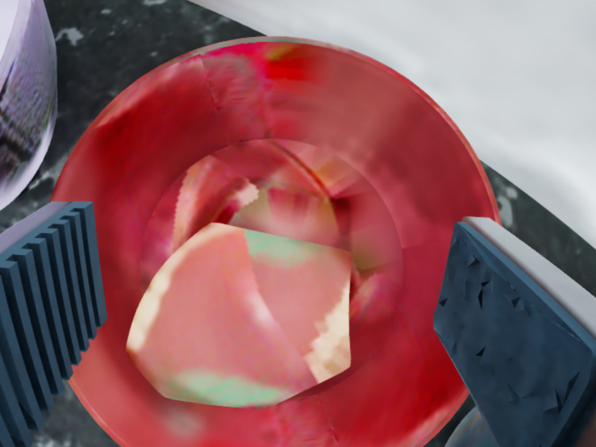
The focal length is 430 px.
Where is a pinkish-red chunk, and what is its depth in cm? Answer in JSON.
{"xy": [214, 336], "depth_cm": 9.7}
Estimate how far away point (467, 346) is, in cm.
6.1
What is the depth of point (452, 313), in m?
0.07
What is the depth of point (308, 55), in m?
0.10
